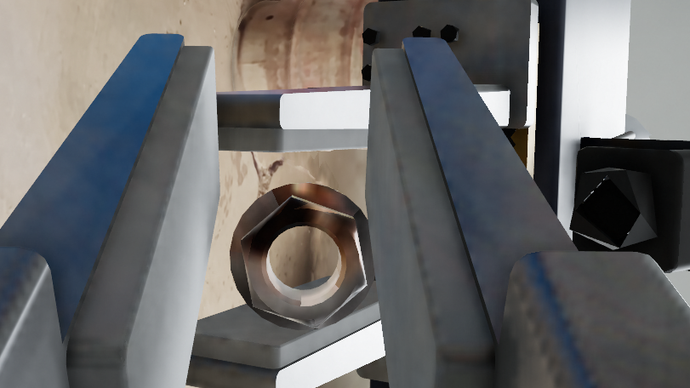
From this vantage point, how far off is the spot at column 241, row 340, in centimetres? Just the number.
11.0
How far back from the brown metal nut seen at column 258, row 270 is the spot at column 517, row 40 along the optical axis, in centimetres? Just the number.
8.4
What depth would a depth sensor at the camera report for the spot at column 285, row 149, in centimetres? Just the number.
10.7
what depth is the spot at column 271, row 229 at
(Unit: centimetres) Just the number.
9.0
